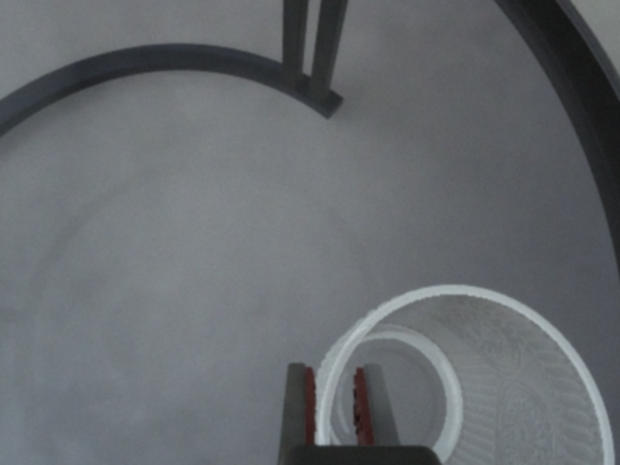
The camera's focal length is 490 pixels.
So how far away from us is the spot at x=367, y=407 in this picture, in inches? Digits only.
5.4
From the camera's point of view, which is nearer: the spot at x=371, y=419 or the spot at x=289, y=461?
spot at x=289, y=461
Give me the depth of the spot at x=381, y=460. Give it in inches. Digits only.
2.9
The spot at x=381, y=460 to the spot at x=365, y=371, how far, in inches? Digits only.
3.1
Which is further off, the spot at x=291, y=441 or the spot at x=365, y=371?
spot at x=365, y=371
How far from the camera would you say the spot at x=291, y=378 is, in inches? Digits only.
5.8
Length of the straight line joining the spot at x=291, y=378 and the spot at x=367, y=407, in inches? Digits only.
0.9
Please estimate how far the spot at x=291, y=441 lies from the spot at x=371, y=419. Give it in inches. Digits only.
0.9
